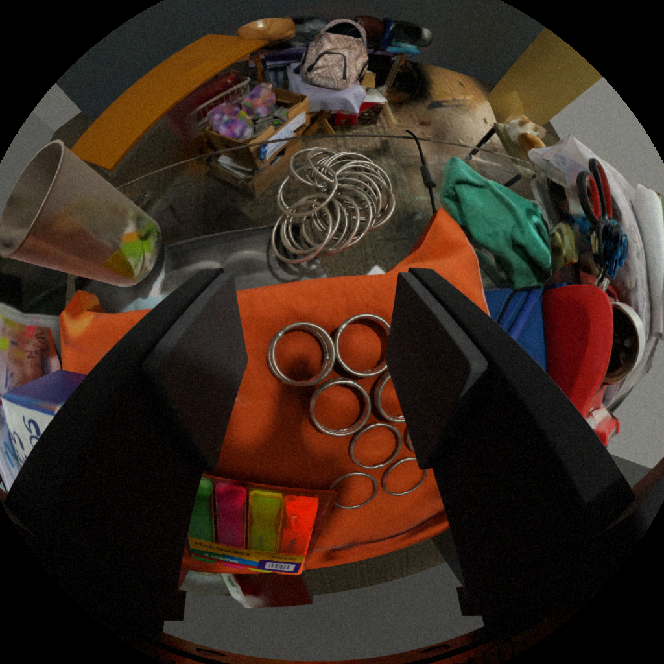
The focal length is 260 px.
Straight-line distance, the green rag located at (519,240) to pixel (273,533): 12.8 in.
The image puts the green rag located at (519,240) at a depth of 7.4 in.
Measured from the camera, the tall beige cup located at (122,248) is 5.3 in away.
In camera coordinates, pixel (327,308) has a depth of 5.9 in.
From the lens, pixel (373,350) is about 6.0 in away.
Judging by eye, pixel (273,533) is 5.6 in from the camera.
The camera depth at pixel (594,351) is 6.3 in.
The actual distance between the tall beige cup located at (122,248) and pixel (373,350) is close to 7.5 in.
